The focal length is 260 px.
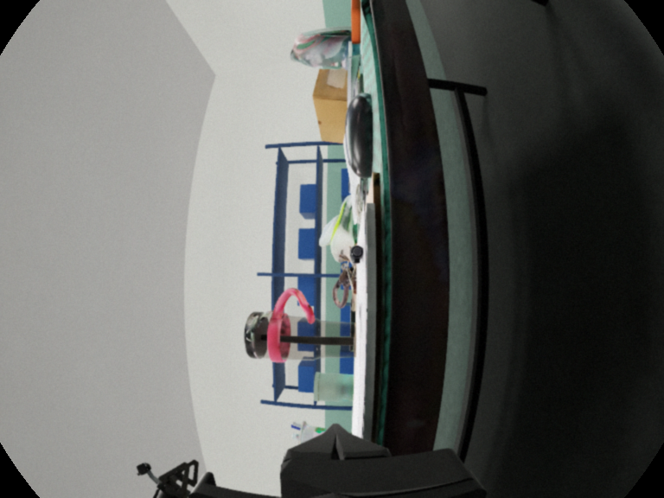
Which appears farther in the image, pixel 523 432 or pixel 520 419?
pixel 520 419

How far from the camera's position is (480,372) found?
3.232ft

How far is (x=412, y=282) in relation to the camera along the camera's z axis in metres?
0.17

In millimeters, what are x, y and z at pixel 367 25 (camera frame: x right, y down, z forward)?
(37, -228, 201)

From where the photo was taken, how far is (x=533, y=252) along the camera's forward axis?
0.89 m

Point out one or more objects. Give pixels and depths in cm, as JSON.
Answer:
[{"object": "clear bottle", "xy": [328, 341], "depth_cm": 42.8}, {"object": "dark grey computer mouse", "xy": [354, 141], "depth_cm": 25.1}, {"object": "jar", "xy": [324, 386], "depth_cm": 77.4}]

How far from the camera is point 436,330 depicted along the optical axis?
6.52 inches

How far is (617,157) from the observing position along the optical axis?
15.76 inches

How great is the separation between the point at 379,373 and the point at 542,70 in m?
1.22

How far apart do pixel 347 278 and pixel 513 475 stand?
50.76 inches

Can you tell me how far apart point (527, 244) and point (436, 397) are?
110.0 cm

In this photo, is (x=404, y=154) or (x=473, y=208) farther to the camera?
(x=473, y=208)

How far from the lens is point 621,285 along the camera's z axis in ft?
1.37

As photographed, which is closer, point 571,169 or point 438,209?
point 438,209

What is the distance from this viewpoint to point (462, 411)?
1402mm

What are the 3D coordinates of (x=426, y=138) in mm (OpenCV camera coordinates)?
(72, -83, 180)

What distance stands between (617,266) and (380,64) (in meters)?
0.84

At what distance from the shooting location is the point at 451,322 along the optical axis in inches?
71.74
